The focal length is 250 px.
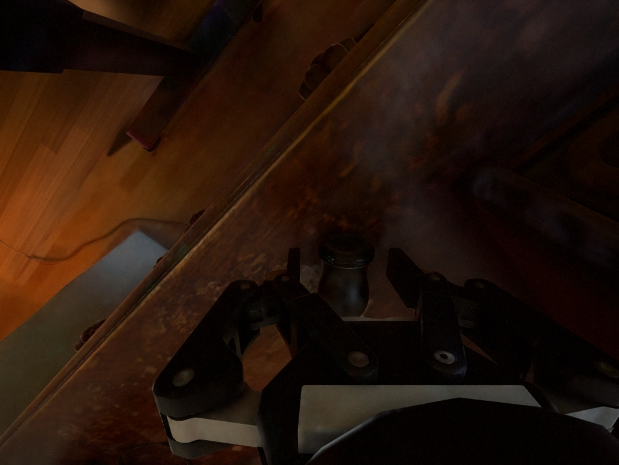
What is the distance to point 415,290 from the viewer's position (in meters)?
0.133

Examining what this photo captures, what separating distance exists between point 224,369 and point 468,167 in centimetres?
17.0

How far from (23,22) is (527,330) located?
0.495m

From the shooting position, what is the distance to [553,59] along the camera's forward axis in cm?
13.1

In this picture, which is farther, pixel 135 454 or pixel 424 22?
pixel 135 454

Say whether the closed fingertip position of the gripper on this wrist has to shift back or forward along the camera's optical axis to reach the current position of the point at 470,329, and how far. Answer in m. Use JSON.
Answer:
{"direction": "back", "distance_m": 0.051}

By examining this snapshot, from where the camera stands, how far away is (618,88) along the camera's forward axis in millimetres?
133

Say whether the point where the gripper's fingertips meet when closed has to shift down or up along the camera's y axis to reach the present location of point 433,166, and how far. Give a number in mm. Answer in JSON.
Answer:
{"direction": "up", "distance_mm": 59}

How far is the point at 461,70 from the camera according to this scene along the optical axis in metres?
0.132

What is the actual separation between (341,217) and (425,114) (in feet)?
0.252

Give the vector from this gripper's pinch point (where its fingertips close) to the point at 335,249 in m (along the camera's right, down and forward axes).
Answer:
(-0.007, -0.007, -0.017)

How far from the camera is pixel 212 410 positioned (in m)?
0.071

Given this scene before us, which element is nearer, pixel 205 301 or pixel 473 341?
pixel 473 341

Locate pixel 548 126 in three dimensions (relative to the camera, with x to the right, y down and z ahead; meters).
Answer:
(0.140, -0.062, 0.147)

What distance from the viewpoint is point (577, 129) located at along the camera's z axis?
14.0 centimetres

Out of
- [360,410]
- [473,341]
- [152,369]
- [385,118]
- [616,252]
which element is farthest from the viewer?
[152,369]

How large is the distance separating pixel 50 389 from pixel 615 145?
0.480 metres

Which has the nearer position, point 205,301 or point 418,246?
point 418,246

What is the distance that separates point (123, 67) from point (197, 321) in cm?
49.8

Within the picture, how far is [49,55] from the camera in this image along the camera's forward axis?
313mm

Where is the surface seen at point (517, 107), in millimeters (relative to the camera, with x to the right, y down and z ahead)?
(117, -70, 142)

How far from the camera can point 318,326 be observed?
0.084 metres

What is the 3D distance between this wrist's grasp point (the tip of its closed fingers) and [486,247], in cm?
11.0

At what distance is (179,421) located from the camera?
0.223 feet

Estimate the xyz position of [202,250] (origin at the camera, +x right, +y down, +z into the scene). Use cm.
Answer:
(-7.7, 1.3, 18.1)

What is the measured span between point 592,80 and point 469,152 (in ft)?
0.221

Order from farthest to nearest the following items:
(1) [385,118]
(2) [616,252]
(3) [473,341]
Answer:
(1) [385,118] → (3) [473,341] → (2) [616,252]
